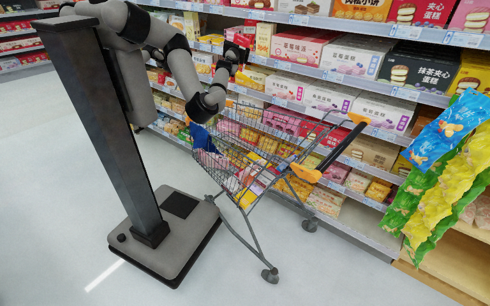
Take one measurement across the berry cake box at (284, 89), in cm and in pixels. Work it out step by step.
Actual size ≈ 9.4 cm
Opposite edges: (283, 96), (288, 78)
Apparent size = sqrt((288 - 283)^2 + (96 - 78)^2) = 19 px
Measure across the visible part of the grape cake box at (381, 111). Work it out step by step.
Actual size ≈ 9.2 cm
Opposite edges: (378, 124), (384, 103)
Apparent size = sqrt((384 - 378)^2 + (124 - 103)^2) = 22 px
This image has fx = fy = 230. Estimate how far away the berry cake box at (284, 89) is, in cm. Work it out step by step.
Distance from the camera = focal length * actual size / apparent size = 230 * 9.4 / 19 = 113.8 cm
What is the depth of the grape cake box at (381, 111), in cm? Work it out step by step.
Distance from the camera = focal length * actual size / apparent size = 230 * 9.2 / 22 = 96.2 cm
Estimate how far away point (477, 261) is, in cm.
124.2
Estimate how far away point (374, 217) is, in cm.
141.0
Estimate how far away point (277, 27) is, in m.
1.474
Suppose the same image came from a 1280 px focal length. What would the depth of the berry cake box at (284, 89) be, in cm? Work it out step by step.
Distance from the camera = focal length * actual size / apparent size = 1280 * 9.4 / 19 = 633.3 cm
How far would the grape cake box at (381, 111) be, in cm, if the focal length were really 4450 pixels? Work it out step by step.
Distance from the camera = focal length * actual size / apparent size = 4450 * 9.2 / 22 = 1860.9 cm
